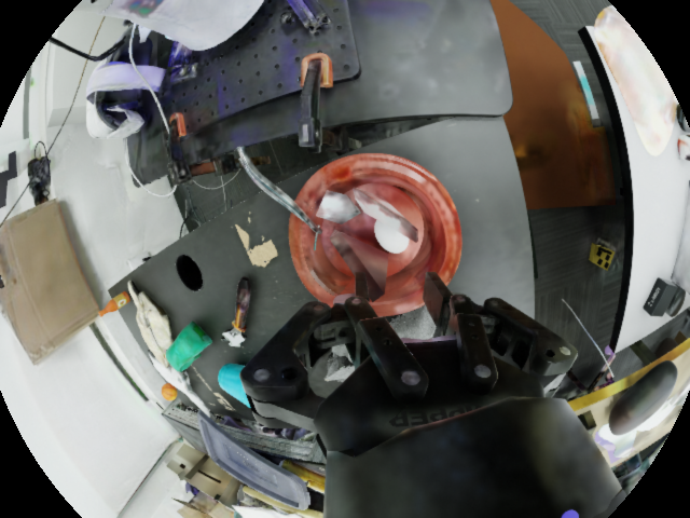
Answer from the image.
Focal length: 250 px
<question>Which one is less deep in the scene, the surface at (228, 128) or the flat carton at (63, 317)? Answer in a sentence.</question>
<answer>Looking at the surface at (228, 128) and the flat carton at (63, 317), the camera sits closer to the surface at (228, 128).</answer>
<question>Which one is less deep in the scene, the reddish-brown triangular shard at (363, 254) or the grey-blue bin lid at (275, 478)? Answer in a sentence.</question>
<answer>Looking at the reddish-brown triangular shard at (363, 254) and the grey-blue bin lid at (275, 478), the camera sits closer to the reddish-brown triangular shard.</answer>
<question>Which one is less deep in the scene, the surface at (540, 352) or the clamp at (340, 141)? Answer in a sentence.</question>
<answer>Looking at the surface at (540, 352) and the clamp at (340, 141), the camera sits closer to the surface at (540, 352).</answer>
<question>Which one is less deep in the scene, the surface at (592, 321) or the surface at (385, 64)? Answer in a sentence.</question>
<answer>Looking at the surface at (592, 321) and the surface at (385, 64), the camera sits closer to the surface at (385, 64).</answer>
